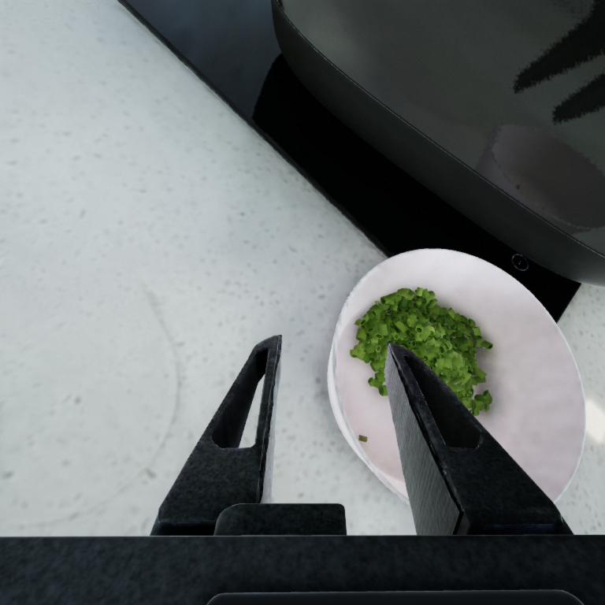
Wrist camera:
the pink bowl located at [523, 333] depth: 18 centimeters.
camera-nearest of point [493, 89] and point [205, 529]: Point [205, 529].
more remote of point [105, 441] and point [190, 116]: Point [190, 116].
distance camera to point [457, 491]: 6 centimeters.
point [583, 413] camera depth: 15 centimeters.
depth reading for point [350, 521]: 16 centimeters.
